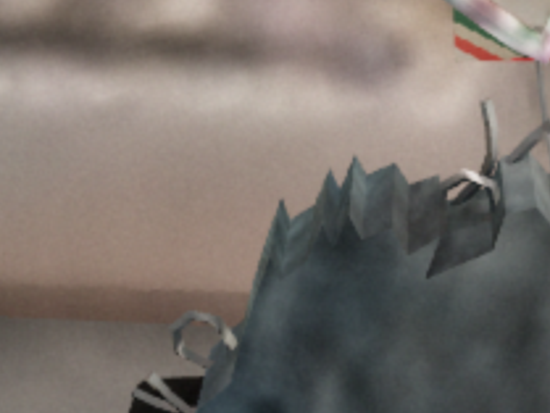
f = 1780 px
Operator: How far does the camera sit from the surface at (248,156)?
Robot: 31.7 cm
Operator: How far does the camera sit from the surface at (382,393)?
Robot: 14.6 cm
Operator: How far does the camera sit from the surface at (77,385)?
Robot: 31.1 cm
